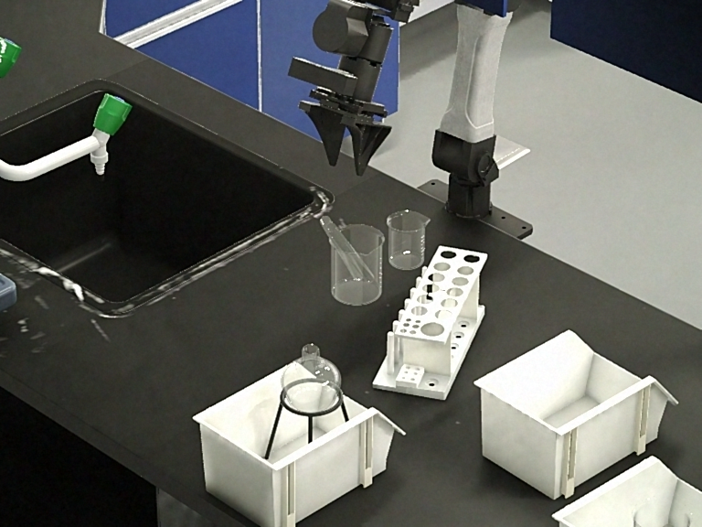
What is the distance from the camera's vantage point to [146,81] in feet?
13.923

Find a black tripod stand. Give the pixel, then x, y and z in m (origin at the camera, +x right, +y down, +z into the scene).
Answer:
(337, 405), at (-0.016, 0.176, 3.285)

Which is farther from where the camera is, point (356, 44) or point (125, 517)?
point (125, 517)

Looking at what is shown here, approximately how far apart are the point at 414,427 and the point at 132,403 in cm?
37.6

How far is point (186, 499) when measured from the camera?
335.7 cm

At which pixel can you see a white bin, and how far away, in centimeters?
(600, 410), 330.0 centimeters

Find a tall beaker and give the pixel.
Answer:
(361, 280)

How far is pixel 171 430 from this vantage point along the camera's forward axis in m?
3.452

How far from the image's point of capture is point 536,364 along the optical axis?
11.186 feet

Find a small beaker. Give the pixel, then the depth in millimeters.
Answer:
(404, 250), 3755 millimeters

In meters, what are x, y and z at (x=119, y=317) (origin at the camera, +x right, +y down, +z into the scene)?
(-0.321, 0.075, 3.673)

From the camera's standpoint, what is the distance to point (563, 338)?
11.261 feet

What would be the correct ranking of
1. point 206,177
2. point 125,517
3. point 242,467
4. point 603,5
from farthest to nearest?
1. point 206,177
2. point 125,517
3. point 242,467
4. point 603,5

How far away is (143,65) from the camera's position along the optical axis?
429.0 centimetres

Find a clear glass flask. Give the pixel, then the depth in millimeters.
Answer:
[313, 379], 3259 millimeters

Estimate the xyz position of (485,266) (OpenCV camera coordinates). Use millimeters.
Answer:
(192, 5, 3785)

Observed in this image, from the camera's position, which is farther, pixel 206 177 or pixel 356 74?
pixel 206 177

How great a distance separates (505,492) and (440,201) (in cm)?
70.7

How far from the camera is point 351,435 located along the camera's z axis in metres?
3.295

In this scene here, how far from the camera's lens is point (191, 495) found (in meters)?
3.346

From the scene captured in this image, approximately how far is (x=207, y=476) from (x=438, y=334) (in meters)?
0.386

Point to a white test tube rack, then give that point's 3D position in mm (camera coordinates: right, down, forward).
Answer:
[428, 341], at (101, 102, 3464)

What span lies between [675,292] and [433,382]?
1.706 metres
